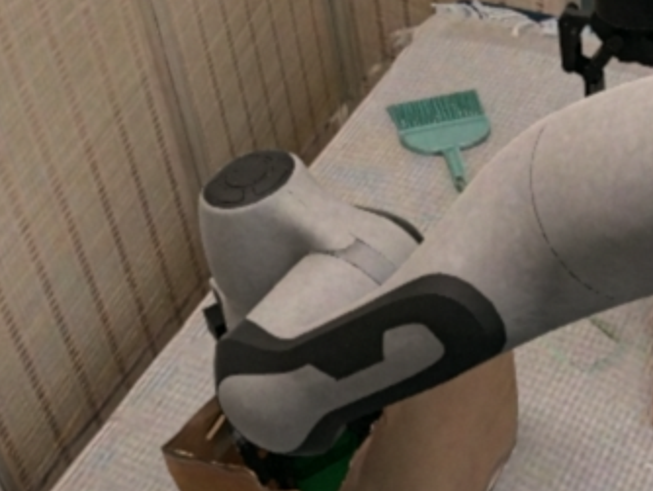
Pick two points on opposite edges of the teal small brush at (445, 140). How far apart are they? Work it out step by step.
True size ≈ 10.5 cm
Edge pixels: (416, 152), (490, 122)
Size in the image = √((490 - 416)² + (152 - 122)²) = 80 px
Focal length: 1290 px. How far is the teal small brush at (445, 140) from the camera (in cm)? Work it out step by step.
Distance from the camera = focal length · true size / size in the image = 1290 · 10.5 / 80 = 169.3 cm
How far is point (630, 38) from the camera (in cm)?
108.6
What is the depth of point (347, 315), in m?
0.751
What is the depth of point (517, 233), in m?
0.677
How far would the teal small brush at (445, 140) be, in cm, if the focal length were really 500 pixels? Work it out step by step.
Distance from the camera = focal length · true size / size in the image = 500 · 10.5 / 80 = 65.6 cm
